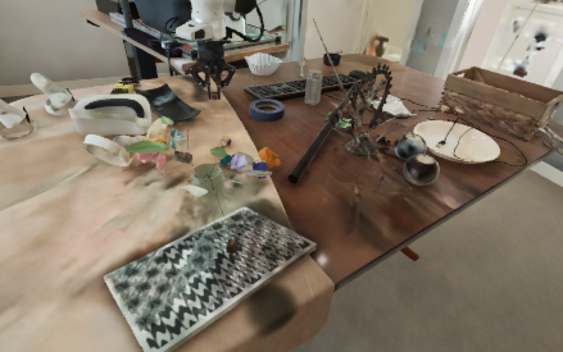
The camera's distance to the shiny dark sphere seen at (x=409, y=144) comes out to 30 inches.
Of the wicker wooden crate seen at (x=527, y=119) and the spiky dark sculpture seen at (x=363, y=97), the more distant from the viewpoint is the wicker wooden crate.
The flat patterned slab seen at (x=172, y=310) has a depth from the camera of 17 inches.
